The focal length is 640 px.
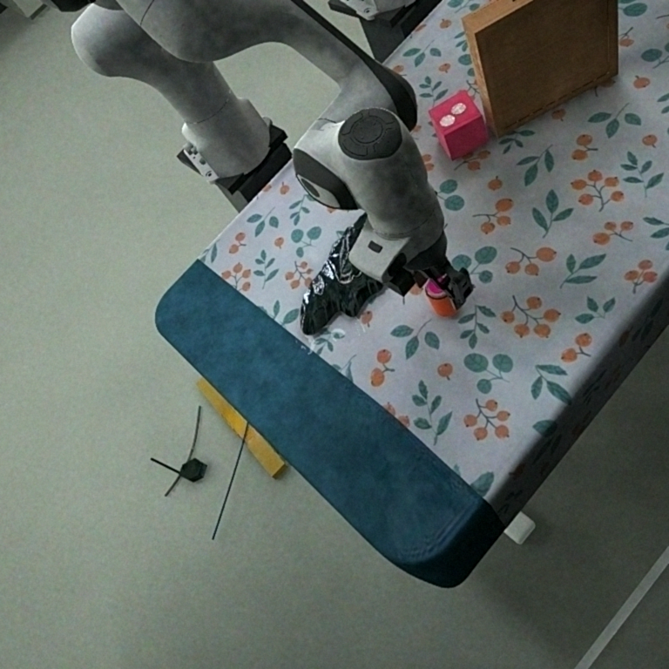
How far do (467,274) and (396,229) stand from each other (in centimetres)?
14.0

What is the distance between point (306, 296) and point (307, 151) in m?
0.356

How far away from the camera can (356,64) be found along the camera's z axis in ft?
2.518

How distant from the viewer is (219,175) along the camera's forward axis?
1.308m

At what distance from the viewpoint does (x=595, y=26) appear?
992 mm

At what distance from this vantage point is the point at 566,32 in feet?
3.229

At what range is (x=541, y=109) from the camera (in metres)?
1.088

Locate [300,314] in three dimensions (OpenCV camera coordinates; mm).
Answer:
(-58, -33, 1076)

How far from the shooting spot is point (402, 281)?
79.8 centimetres

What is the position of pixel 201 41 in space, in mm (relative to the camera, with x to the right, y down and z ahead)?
(-145, -320, 699)

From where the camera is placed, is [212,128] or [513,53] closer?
[513,53]

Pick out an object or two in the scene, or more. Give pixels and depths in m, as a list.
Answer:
- pink cube (465, 129): 1.071 m
- black hexagonal block (197, 468): 1.836 m

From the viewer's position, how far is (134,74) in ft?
3.584

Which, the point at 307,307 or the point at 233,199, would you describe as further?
the point at 233,199

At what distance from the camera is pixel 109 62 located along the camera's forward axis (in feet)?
3.456

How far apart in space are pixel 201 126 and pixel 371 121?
2.023ft

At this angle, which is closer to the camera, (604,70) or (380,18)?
(604,70)

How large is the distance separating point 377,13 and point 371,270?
0.841m
